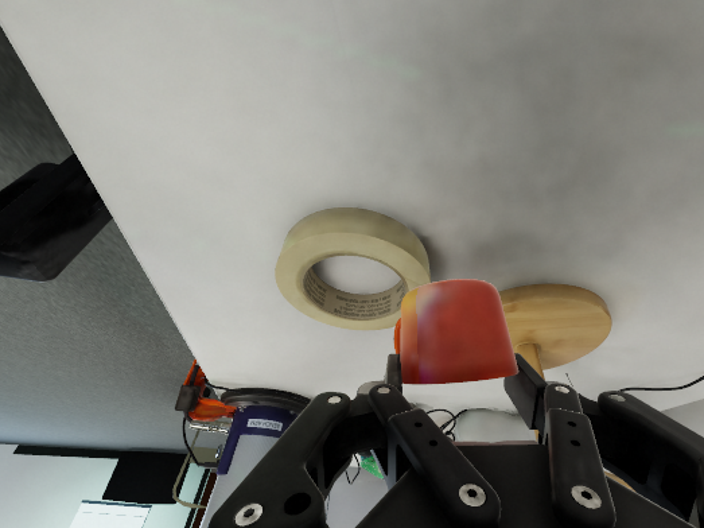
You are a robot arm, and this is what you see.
Compute the depth of the red orange cup @ (448, 330) in camera coordinates. No need to be exact. Tell me briefly. -> The red orange cup @ (448, 330) sits about 5 in away.
Checking: how far is the roll tape @ (334, 233) from the point at (571, 113)? No need to be exact. Tell me briefly. -> Looks like 6 in.
Quick one: the roll tape @ (334, 233) or the point at (249, 415), which is farther out from the camera? Tell me briefly. -> My answer is the point at (249, 415).
I'd like the distance from the camera to the point at (491, 26). No need to be exact. Tell me briefly. -> The camera is 5 in from the point at (491, 26).
